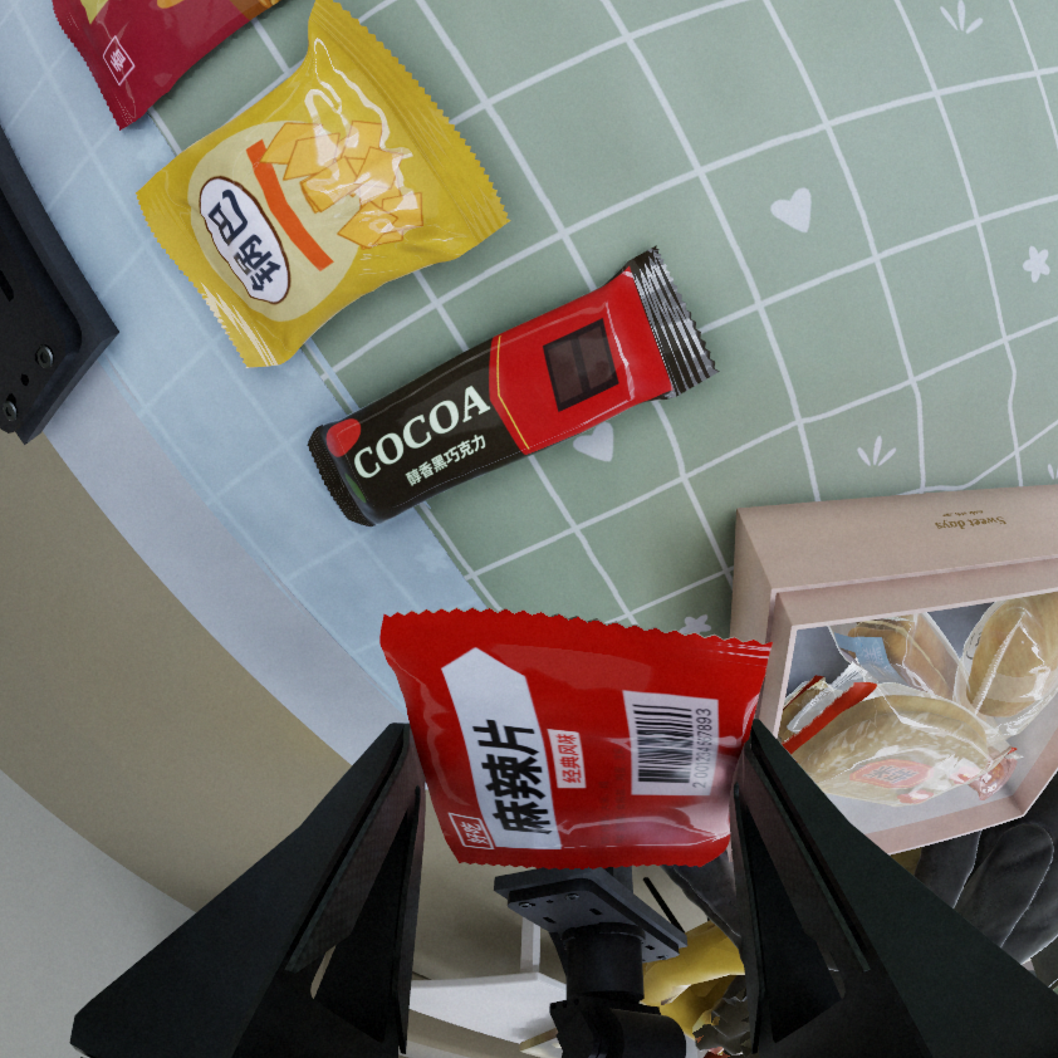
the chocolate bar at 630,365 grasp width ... 4.2 centimetres
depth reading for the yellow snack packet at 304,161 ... 12.5 centimetres
